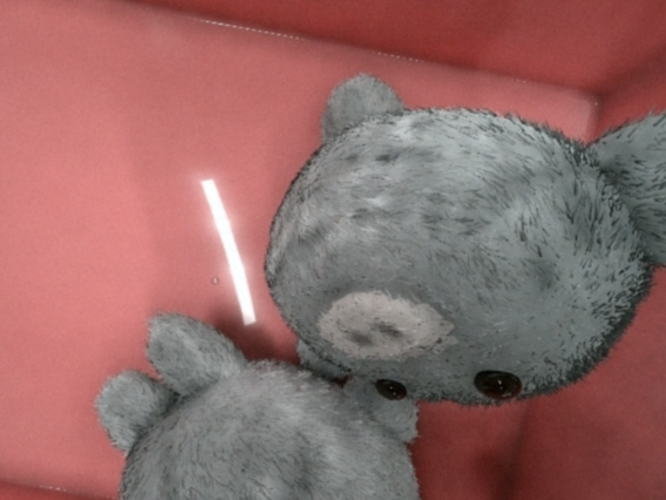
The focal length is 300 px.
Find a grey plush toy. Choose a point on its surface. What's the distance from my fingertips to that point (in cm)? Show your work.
Where the fingertips would meet: at (292, 497), depth ≈ 10.0 cm
Grey plush toy: at (291, 485), depth ≈ 7.6 cm
Forward = object depth - fingertip depth = 7.6 - 10.0 = -2.4 cm
Right of the fingertips ≈ 0.1 cm
Down from the fingertips ≈ -2.1 cm
Straight-line distance = √(forward² + right² + down²) = √((-2.4)² + 0.1² + (-2.1)²) = 3.2 cm
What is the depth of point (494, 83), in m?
0.132
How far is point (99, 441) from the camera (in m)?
0.137
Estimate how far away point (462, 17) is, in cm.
10.8
